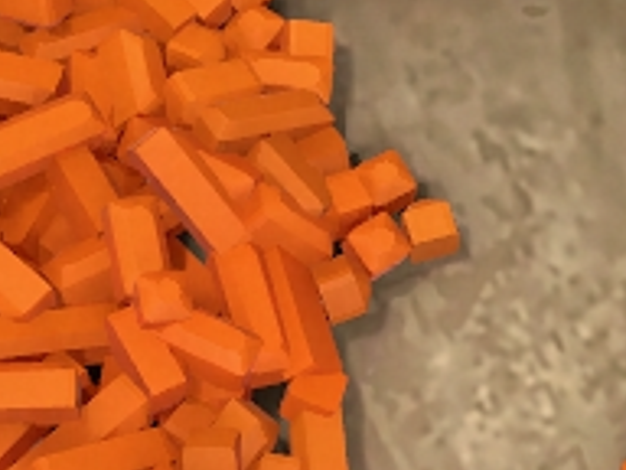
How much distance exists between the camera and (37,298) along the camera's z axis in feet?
1.267

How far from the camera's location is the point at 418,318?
0.405m

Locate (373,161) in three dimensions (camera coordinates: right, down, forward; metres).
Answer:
(0.009, -0.011, 0.408)

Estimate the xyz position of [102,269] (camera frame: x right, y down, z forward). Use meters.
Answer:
(-0.030, 0.005, 0.393)

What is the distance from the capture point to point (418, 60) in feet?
1.388

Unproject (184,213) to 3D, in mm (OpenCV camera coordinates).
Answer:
(-19, -3, 396)

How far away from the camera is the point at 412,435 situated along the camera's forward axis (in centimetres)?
39.8

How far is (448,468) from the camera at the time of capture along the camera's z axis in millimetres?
396

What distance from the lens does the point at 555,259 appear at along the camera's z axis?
1.342ft

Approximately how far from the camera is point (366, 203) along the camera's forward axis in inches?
15.88

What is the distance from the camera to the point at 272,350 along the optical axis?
1.280 feet

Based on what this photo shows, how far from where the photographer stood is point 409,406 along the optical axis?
0.400 m
